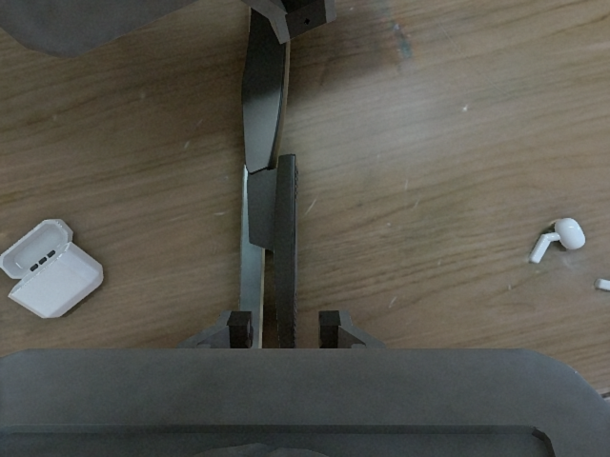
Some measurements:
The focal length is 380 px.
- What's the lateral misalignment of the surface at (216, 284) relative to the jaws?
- 5 centimeters to the left.
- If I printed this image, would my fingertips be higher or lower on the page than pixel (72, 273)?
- Lower.
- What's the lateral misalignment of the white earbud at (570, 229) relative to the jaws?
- 19 centimeters to the right.
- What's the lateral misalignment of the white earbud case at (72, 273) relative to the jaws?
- 14 centimeters to the left.
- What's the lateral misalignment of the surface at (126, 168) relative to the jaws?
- 12 centimeters to the left.
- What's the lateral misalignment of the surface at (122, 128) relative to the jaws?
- 12 centimeters to the left.
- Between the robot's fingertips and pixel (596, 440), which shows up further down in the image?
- Pixel (596, 440).
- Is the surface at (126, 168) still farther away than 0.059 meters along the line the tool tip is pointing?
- Yep.
